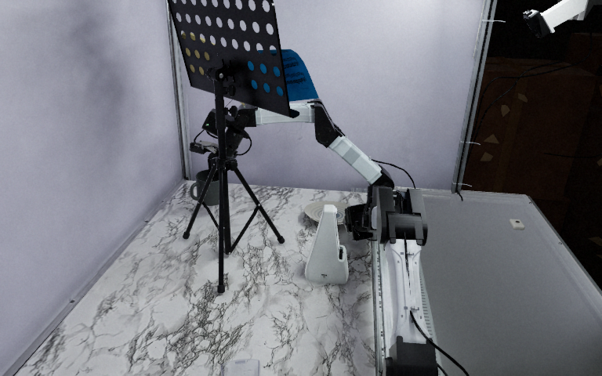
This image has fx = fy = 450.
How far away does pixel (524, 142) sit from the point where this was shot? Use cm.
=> The depth is 206.6 cm.
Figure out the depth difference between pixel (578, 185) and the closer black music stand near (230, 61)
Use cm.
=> by 114.3 cm
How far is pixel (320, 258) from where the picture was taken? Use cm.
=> Approximately 113.4 cm.
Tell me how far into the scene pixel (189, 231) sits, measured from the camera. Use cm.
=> Roughly 131.5 cm from the viewpoint.
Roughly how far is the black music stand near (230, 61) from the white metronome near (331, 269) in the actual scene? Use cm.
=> 56.8 cm
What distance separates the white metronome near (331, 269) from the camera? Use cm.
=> Maybe 114.0 cm.
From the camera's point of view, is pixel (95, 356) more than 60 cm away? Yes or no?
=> Yes
